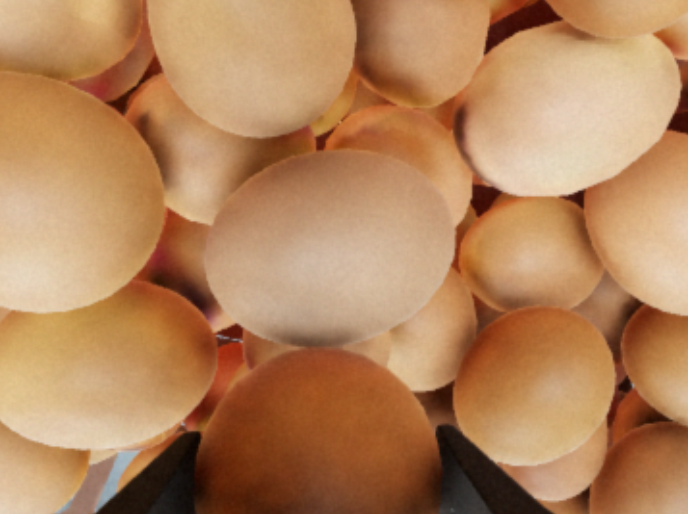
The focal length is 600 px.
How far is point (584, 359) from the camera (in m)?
0.159
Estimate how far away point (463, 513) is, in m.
0.089
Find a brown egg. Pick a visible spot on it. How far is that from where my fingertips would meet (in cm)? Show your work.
Where the fingertips would meet: at (319, 454), depth ≈ 11.1 cm
Brown egg: at (332, 503), depth ≈ 7.9 cm
Forward = object depth − fingertip depth = 7.9 − 11.1 = -3.2 cm
Right of the fingertips ≈ 0.3 cm
Down from the fingertips ≈ -0.5 cm
Straight-line distance = √(forward² + right² + down²) = √((-3.2)² + 0.3² + (-0.5)²) = 3.3 cm
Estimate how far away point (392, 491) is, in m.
0.083
